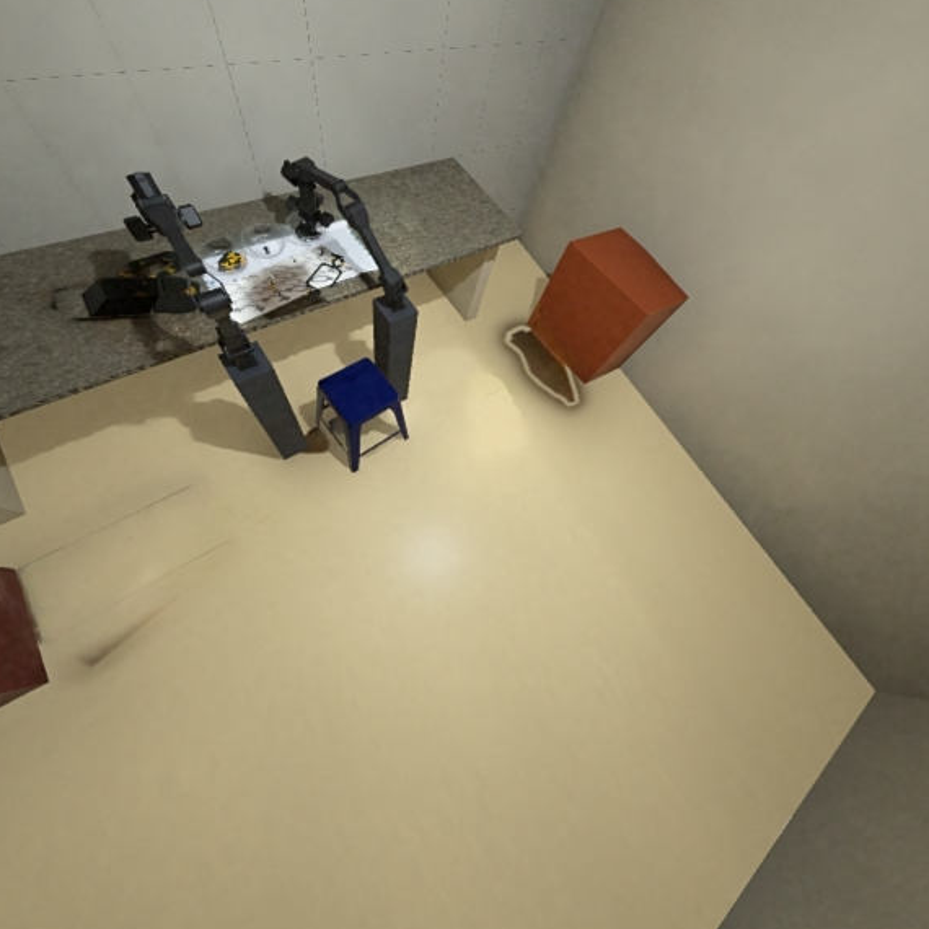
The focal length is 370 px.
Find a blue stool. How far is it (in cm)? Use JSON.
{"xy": [370, 395], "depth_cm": 169.5}
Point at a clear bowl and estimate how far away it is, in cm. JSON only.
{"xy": [274, 235], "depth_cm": 155.2}
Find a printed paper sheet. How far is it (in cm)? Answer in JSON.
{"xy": [289, 289], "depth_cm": 147.1}
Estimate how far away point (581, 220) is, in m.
2.45
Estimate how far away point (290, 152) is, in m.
1.56
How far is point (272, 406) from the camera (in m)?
1.50
